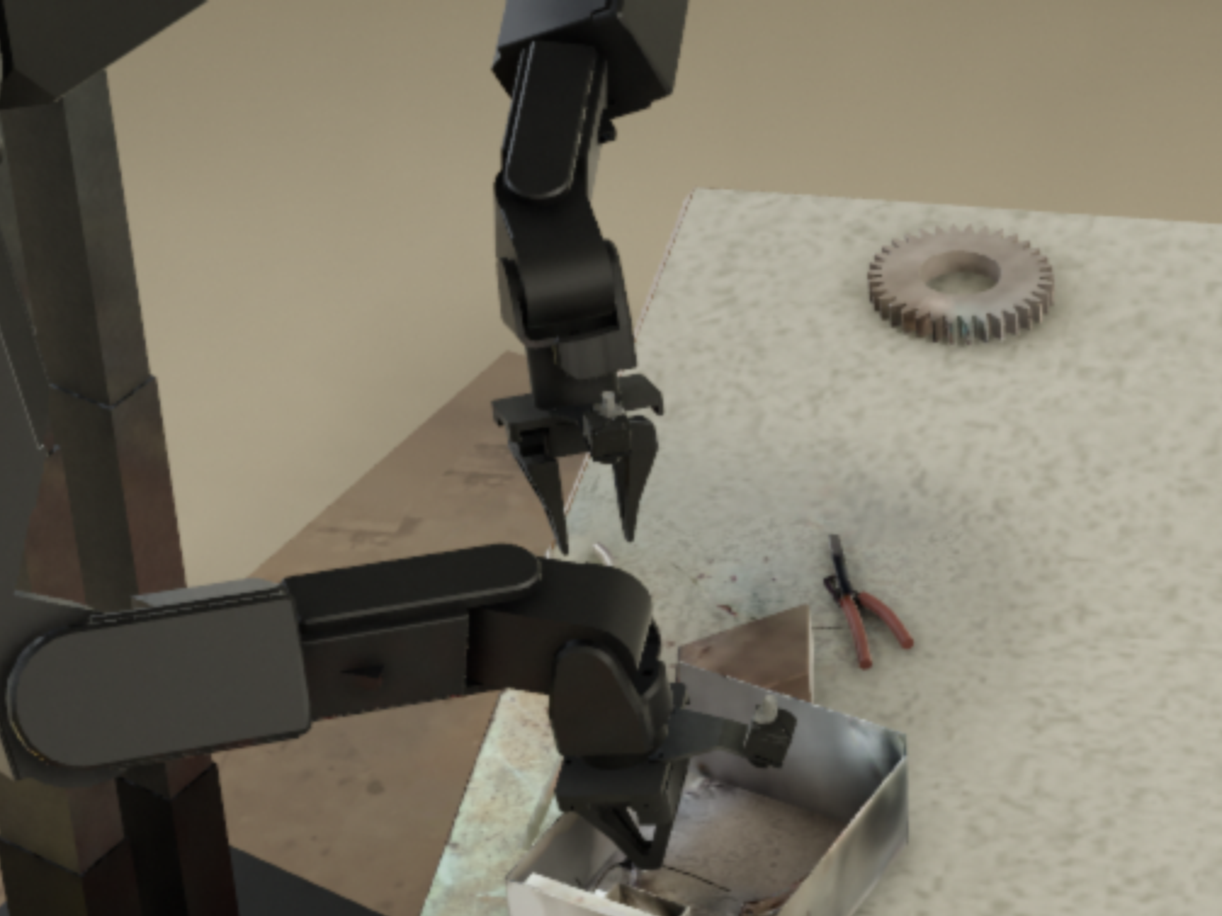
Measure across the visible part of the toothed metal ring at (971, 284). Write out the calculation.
Real size ≈ 13.7 cm
Edge pixels: (867, 284), (1054, 284)
Apparent size = 1054 − 867 = 187 px
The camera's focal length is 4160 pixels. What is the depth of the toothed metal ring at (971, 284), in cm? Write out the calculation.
Distance = focal length × real size ÷ apparent size = 4160 × 13.7 ÷ 187 = 304.8 cm
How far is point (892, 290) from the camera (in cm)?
304.6
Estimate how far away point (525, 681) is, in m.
2.419
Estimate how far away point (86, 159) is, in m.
2.608
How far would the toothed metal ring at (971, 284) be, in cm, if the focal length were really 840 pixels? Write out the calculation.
Distance = focal length × real size ÷ apparent size = 840 × 13.7 ÷ 187 = 61.5 cm
